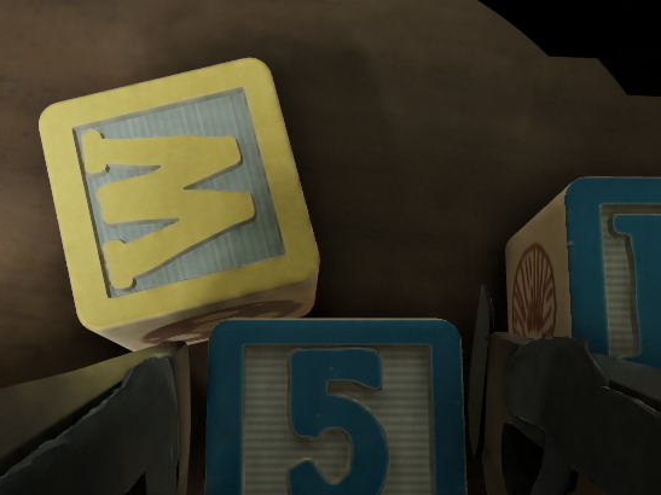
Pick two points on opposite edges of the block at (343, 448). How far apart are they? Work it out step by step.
True size ≈ 3.0 cm
Opposite edges: (205, 448), (464, 448)
Apparent size = 464 - 205 = 259 px
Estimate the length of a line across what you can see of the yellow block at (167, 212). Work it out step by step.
True size ≈ 3.0 cm
Opposite edges: (61, 238), (299, 181)
Apparent size = √((299 - 61)² + (238 - 181)²) = 245 px
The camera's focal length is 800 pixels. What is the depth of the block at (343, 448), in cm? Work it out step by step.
Depth = focal length × true size / apparent size = 800 × 3.0 / 259 = 9.3 cm
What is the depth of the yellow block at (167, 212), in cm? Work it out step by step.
Depth = focal length × true size / apparent size = 800 × 3.0 / 245 = 9.8 cm
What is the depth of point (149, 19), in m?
0.136
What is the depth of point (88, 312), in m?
0.096
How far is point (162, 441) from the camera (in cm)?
7.8
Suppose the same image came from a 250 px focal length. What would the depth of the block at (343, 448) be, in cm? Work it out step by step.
Depth = focal length × true size / apparent size = 250 × 3.0 / 259 = 2.9 cm
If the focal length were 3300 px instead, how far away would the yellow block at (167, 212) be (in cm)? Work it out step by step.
Depth = focal length × true size / apparent size = 3300 × 3.0 / 245 = 40.4 cm
